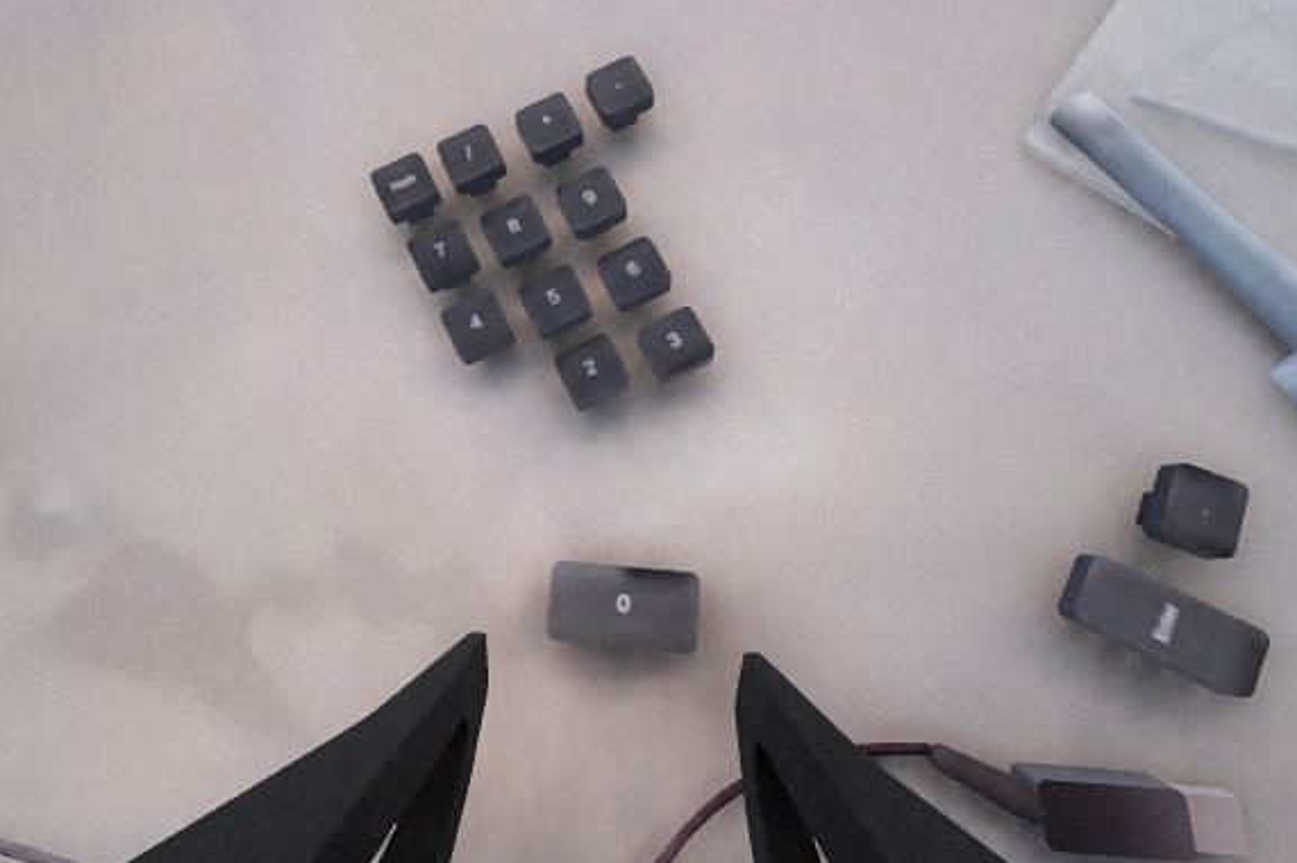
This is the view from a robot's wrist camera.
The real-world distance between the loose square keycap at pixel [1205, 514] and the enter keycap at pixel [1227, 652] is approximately 2.9 cm.
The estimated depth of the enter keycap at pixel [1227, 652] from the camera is 12.1 cm.
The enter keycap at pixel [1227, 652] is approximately 1.7 cm in width.
